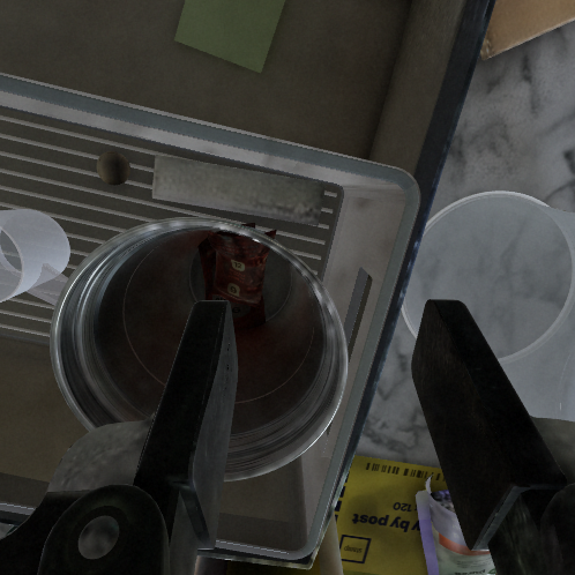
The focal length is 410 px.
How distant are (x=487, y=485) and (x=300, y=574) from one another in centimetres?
16.7

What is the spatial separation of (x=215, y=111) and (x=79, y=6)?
0.289 ft

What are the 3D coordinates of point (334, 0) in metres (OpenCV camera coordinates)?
(0.025, -0.155, 0.218)

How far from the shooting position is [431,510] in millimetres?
288

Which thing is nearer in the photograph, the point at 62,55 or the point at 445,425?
the point at 445,425

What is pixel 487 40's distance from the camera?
0.215 meters

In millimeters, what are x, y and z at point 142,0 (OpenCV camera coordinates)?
(-78, -154, 218)

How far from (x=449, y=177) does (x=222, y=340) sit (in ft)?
0.722

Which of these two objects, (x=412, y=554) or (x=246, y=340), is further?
(x=412, y=554)

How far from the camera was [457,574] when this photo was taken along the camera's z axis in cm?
30.6

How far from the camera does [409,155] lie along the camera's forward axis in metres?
0.162

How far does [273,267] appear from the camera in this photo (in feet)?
0.818

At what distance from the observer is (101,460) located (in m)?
0.054

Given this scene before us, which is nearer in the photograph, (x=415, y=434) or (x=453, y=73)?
(x=453, y=73)

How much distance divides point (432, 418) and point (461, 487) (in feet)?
0.048

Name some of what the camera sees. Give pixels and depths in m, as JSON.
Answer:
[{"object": "wooden block", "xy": [536, 0], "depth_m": 0.207}, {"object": "grey block", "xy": [172, 185], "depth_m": 0.224}, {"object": "green sticky note", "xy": [229, 23], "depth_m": 0.219}, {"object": "red packet", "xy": [233, 273], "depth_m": 0.219}]

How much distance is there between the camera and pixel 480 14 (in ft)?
0.404

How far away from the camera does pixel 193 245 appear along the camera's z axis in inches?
9.04
